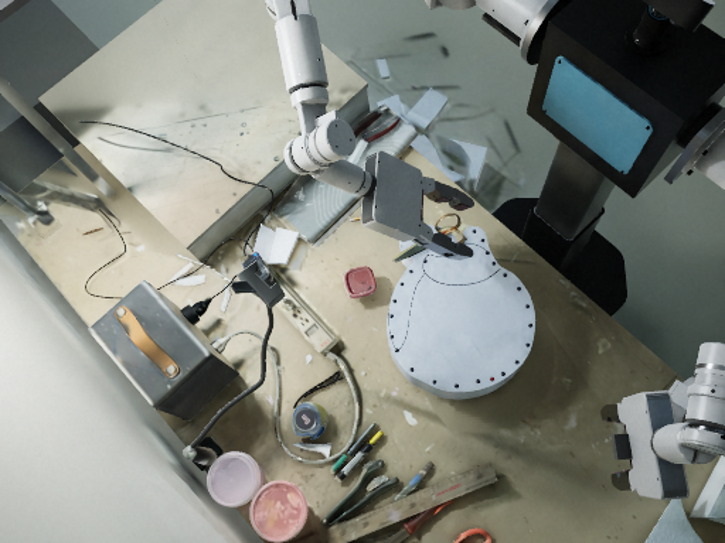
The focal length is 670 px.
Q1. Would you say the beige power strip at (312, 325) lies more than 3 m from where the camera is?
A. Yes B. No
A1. B.

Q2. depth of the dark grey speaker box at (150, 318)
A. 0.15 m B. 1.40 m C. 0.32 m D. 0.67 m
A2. B.

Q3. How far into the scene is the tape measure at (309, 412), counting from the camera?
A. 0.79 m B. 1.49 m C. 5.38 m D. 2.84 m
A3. B.

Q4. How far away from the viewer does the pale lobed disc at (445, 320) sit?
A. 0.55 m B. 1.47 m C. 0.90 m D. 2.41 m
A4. B.

